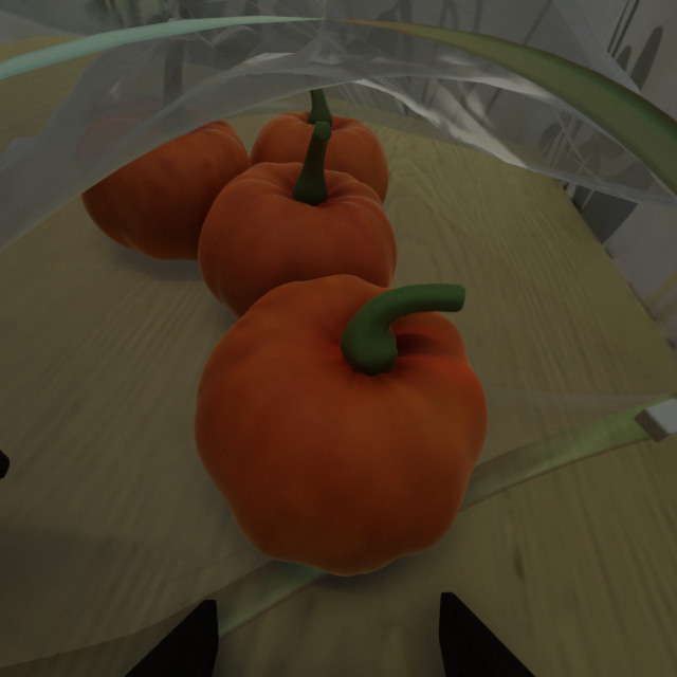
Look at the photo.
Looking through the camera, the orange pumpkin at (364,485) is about 71 millimetres away.
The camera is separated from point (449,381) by 88 millimetres.
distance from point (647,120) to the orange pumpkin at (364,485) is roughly 66 millimetres
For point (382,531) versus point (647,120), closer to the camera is point (647,120).
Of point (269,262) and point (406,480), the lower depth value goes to point (406,480).
